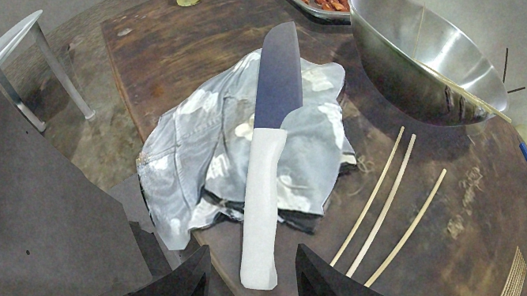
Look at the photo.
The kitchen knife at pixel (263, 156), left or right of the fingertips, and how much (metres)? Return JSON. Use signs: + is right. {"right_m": 0.008}
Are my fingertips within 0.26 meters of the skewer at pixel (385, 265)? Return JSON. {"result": true}
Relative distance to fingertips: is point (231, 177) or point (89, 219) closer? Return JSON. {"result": "point (231, 177)"}
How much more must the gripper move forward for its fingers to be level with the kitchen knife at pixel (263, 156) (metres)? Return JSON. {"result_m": 0.067}
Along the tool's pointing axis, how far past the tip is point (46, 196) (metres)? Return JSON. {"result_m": 0.044}
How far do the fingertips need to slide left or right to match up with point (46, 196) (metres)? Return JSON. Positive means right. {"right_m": -0.210}
